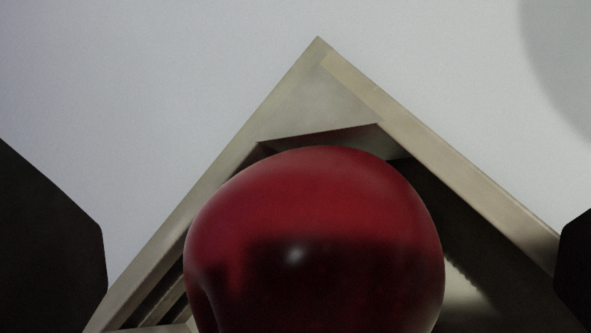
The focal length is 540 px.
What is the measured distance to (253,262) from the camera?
0.134m

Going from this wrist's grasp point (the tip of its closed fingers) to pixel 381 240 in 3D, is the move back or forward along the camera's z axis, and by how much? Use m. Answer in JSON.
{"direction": "forward", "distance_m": 0.048}

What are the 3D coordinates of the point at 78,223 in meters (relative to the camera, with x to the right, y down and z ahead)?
(-0.031, 0.008, 0.079)

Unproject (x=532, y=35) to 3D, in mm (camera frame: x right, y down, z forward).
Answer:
(86, -47, 196)

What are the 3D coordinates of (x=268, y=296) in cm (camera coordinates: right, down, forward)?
(-0.7, 3.1, 13.1)

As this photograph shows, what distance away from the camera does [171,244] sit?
0.186 m

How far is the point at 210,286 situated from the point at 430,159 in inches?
2.72

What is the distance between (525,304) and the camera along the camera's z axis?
0.178 meters

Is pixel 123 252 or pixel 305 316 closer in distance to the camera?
pixel 305 316

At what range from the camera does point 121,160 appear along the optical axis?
275 mm

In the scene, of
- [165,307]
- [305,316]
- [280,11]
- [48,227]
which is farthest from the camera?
[280,11]

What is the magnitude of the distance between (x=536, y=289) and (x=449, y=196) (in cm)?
4.1

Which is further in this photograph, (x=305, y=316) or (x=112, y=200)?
(x=112, y=200)

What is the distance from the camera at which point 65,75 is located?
12.04 inches

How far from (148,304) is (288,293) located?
0.325 feet

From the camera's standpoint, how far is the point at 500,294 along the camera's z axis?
0.597 feet

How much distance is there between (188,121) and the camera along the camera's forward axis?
26.0 centimetres

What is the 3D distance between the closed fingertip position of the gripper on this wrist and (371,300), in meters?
0.049

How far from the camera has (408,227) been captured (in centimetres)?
14.3

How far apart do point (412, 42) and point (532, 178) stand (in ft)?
0.230

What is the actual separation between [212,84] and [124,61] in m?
0.061

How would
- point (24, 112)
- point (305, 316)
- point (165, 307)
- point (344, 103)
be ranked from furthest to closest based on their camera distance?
point (24, 112)
point (165, 307)
point (344, 103)
point (305, 316)

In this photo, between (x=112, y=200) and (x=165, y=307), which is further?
(x=112, y=200)

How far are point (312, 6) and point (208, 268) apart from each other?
0.467 feet

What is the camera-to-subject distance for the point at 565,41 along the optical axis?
7.52 inches

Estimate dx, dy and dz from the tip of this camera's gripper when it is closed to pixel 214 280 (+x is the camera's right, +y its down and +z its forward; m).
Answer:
(-0.027, 0.015, 0.049)

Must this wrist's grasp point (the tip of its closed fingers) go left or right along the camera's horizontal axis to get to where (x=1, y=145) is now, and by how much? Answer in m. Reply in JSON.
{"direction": "left", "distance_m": 0.038}
